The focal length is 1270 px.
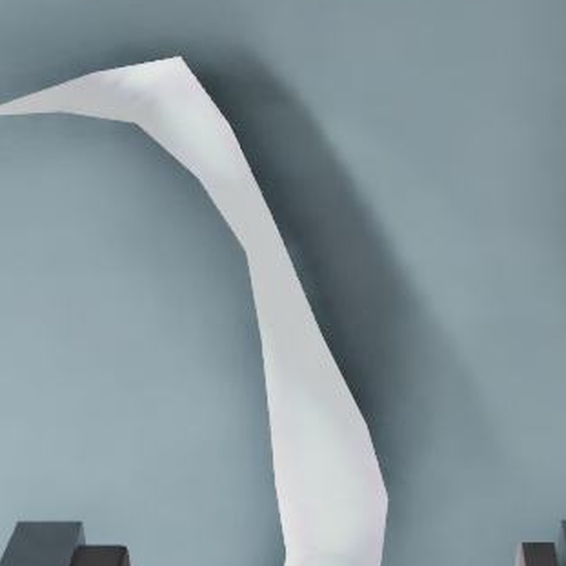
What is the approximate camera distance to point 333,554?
0.335 ft

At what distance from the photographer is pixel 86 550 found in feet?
0.257

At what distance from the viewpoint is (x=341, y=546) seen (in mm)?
101

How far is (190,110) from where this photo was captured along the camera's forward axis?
90 mm

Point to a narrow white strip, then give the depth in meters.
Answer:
(330,437), 0.096 meters

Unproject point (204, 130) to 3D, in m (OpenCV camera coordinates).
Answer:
(-0.005, -0.011, 0.090)

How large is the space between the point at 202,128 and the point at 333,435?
2.5cm

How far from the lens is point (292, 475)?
3.95 inches

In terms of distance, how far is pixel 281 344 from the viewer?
95 millimetres

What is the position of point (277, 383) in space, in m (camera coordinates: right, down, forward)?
(0.000, 0.008, 0.097)

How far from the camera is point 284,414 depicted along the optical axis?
9.8cm

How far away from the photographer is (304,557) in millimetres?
107
